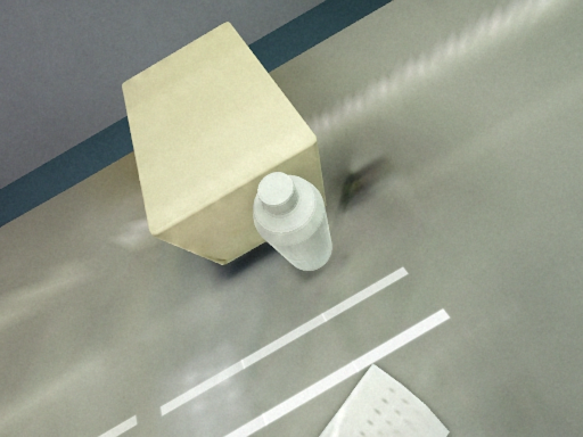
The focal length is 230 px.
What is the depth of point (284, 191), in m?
0.184
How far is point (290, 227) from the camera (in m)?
0.200
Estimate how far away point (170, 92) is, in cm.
32.6
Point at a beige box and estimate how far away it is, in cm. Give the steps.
Location: (200, 165)
Edges: (142, 192), (291, 104)
Span in the image = √((291 − 142)² + (192 − 104)²) = 173 px
Physical span ≈ 19.8 cm
Depth = focal length × physical span / span in the image = 230 × 19.8 / 173 = 26.3 cm
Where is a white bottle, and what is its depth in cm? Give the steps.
Location: (286, 235)
Edges: (267, 242), (325, 210)
Span in the image = √((325 − 267)² + (242 − 210)²) = 66 px
Physical span ≈ 6.3 cm
Depth = focal length × physical span / span in the image = 230 × 6.3 / 66 = 22.0 cm
